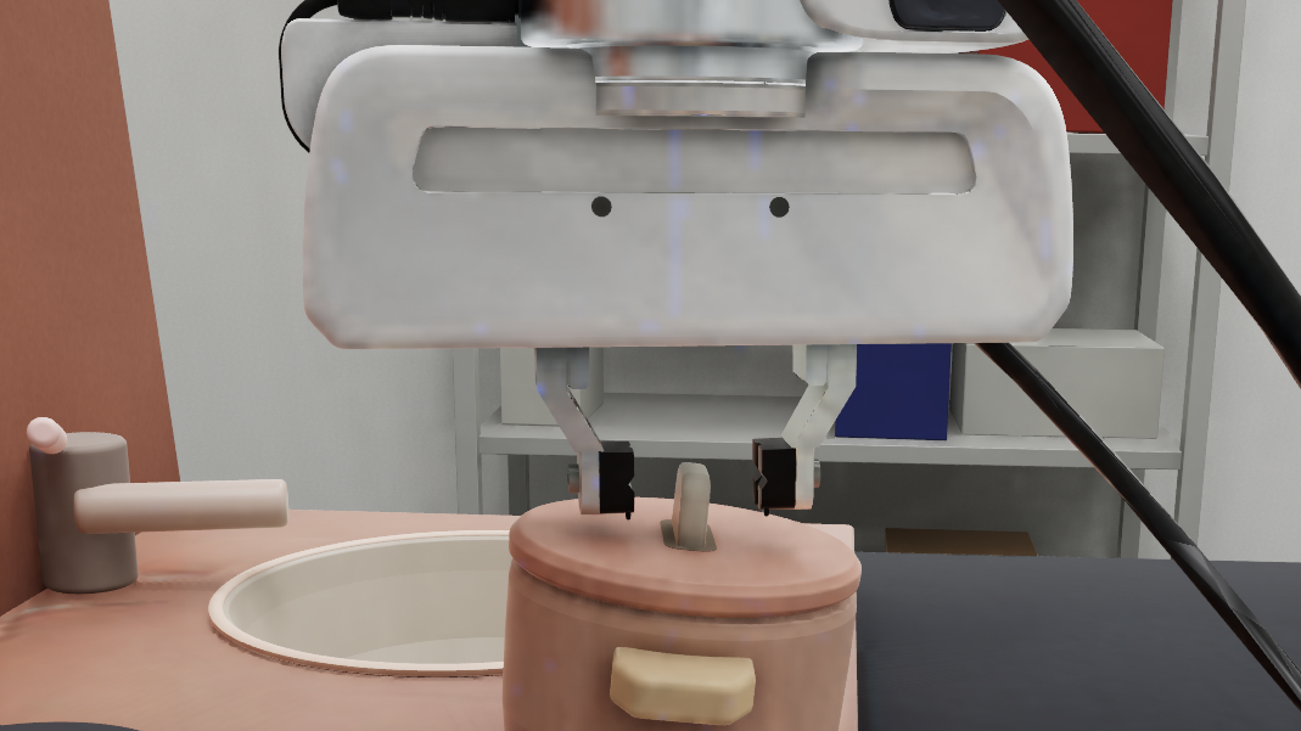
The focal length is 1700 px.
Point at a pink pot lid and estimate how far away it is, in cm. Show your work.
Position in the image: (732, 551)
Opposite edges: (517, 519), (856, 557)
Size in the image = √((856 − 517)² + (557 − 519)²) = 341 px
True size ≈ 9.5 cm
Depth = focal length × true size ÷ size in the image = 1700 × 9.5 ÷ 341 = 47.4 cm
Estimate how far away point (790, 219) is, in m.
0.438
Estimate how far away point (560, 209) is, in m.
0.428
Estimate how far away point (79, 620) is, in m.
0.658
